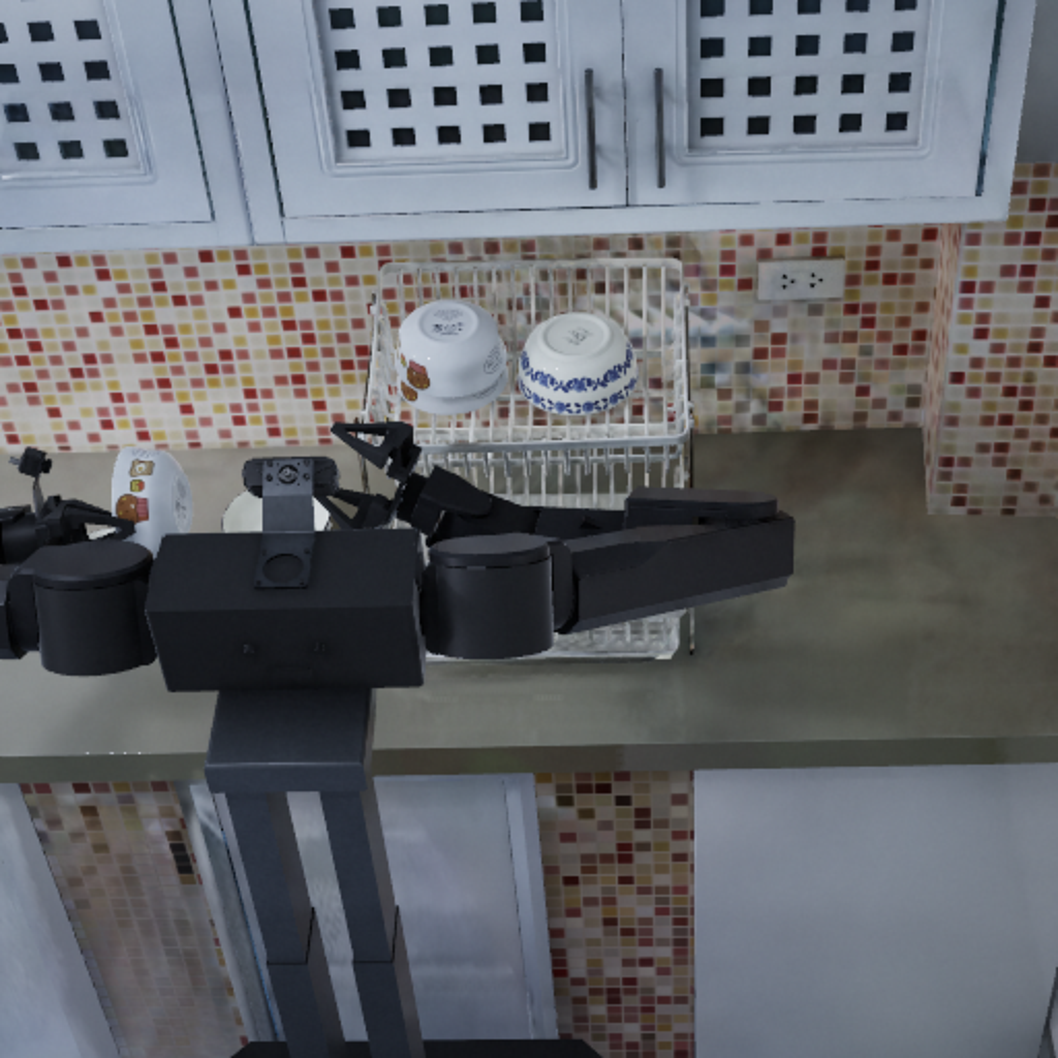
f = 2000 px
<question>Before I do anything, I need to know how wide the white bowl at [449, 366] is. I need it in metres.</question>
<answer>Approx. 0.14 metres</answer>
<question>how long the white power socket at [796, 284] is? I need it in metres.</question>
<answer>Approx. 0.12 metres</answer>
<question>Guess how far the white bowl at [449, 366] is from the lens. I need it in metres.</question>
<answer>Approx. 2.45 metres</answer>
